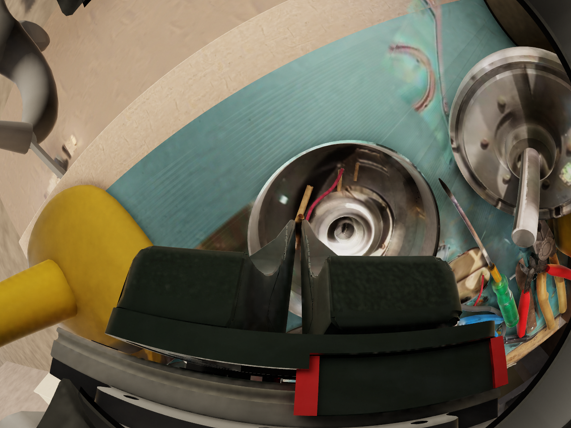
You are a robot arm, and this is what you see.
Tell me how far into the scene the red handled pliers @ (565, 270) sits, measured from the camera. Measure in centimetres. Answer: Approximately 16.0 centimetres.
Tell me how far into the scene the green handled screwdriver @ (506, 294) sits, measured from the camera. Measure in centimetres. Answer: Approximately 18.2 centimetres.
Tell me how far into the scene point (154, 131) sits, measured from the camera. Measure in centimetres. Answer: Approximately 18.7 centimetres.
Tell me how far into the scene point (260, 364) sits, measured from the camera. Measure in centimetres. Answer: Approximately 2.7 centimetres.
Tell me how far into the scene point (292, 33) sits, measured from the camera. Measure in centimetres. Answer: Approximately 16.0 centimetres.
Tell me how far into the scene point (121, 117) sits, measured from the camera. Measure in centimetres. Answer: Approximately 18.6 centimetres.
